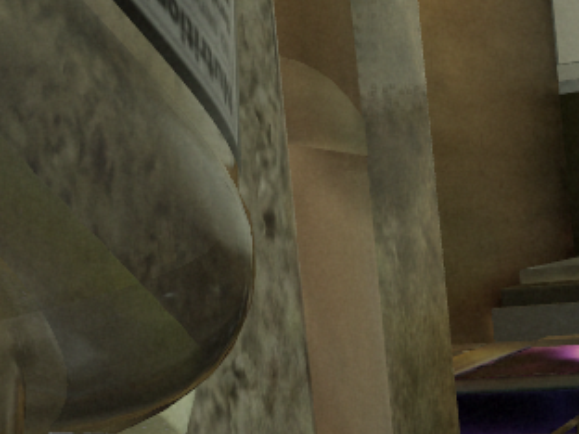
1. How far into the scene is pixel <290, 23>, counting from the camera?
About 771 mm
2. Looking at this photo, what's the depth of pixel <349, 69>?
About 838 mm
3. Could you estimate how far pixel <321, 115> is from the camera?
About 797 mm
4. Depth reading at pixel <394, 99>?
About 947 mm
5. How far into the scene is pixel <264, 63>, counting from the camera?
About 522 mm
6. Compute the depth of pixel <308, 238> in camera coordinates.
About 766 mm
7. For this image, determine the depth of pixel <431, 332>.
About 968 mm
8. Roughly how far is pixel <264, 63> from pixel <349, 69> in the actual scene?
About 321 mm
